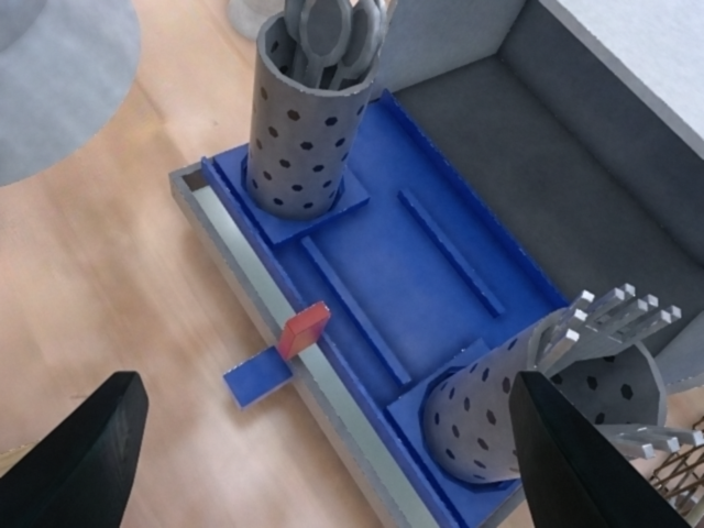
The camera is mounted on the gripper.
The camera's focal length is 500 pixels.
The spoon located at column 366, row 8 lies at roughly 21.7 centimetres from the camera.
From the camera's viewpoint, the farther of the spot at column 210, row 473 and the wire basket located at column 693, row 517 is the spot at column 210, row 473.
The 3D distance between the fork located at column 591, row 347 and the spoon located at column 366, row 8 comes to 17.0 centimetres.
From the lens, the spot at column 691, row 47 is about 23.5 centimetres away.
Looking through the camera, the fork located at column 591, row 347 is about 19.6 centimetres away.
